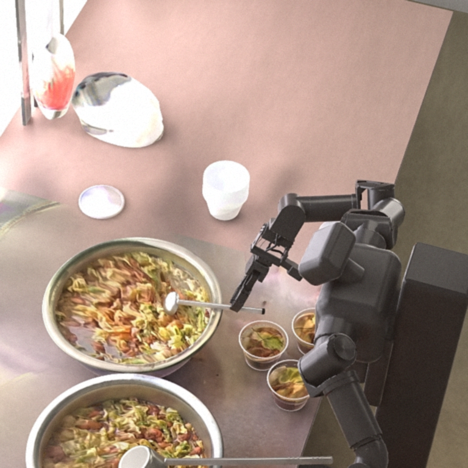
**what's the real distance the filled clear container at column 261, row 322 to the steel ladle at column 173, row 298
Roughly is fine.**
The Euclidean distance from the filled clear container at column 261, row 322 to the steel ladle at column 173, row 298 measures 0.3m.

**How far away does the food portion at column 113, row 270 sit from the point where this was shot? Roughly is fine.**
Judging by eye, the food portion at column 113, row 270 is 4.5m from the camera.

